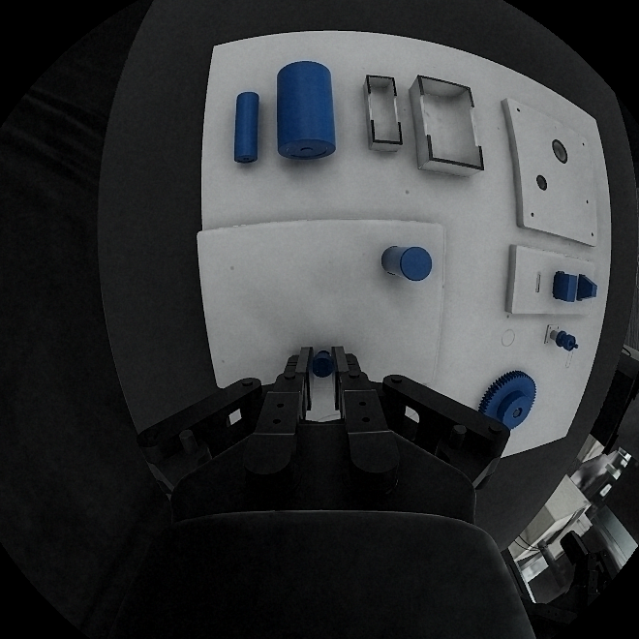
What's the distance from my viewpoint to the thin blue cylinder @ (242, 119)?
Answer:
12.4 cm.
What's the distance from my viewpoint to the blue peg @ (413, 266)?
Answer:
11.3 cm.
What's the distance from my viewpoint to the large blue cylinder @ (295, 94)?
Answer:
10.5 cm.
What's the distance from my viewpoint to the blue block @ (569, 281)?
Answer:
13.4 cm.
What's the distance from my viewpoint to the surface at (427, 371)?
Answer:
16.5 cm.
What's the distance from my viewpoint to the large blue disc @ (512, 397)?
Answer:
16.9 cm.
